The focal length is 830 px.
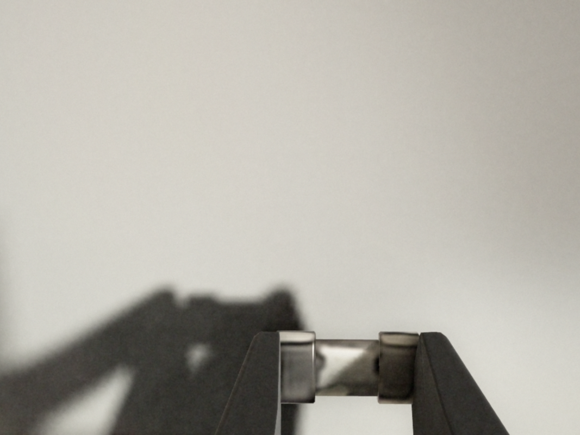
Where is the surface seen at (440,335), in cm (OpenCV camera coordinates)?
(2.0, 1.6, 11.0)

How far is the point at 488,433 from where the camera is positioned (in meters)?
0.091

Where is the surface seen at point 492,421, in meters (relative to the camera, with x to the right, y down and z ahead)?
(0.023, 0.023, 0.093)

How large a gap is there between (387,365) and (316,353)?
1.0cm

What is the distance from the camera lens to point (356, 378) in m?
0.118

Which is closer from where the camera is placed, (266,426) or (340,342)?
(266,426)

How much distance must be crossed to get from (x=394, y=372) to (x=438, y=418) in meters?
0.020

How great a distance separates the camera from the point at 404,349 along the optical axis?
11.7 cm

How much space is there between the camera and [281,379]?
0.384 ft

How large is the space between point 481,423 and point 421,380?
19 millimetres

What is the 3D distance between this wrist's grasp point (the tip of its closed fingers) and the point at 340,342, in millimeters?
3

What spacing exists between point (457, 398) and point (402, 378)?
21 mm

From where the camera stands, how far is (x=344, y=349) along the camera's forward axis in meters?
0.117

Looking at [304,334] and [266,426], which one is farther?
[304,334]

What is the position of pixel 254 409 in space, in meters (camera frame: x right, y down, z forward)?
(-0.004, 0.022, 0.095)

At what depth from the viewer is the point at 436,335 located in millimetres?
110

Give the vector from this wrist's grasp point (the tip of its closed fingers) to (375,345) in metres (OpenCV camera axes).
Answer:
(0.004, -0.002, 0.001)

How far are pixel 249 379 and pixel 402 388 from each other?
0.028 metres

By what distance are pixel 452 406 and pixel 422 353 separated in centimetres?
1.6

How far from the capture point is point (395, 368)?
117mm

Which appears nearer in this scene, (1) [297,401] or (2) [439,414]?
(2) [439,414]

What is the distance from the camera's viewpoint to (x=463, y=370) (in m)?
0.102

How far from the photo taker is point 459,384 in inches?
3.90
